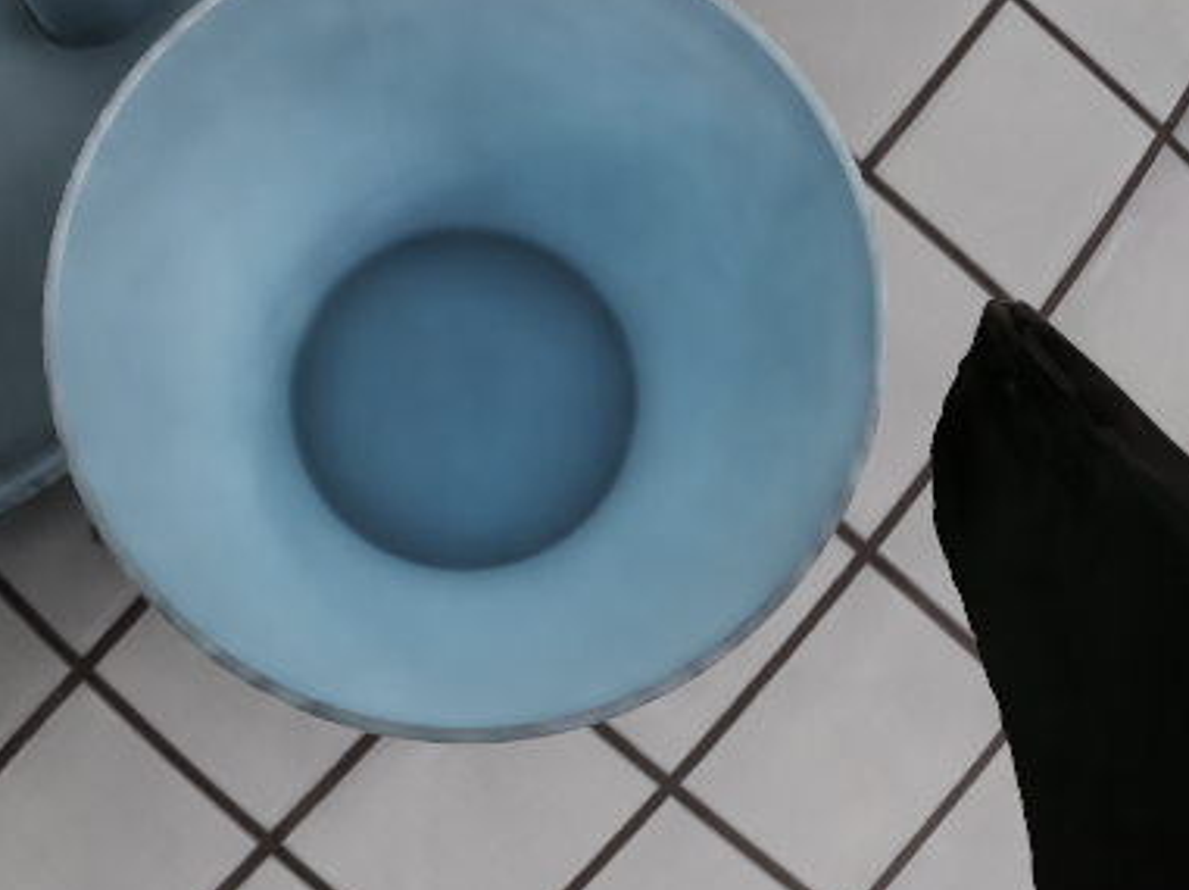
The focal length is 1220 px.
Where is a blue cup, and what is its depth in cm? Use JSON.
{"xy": [610, 316], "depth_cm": 18.4}
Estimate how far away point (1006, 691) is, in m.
0.102
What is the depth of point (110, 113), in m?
0.106
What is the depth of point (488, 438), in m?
0.180
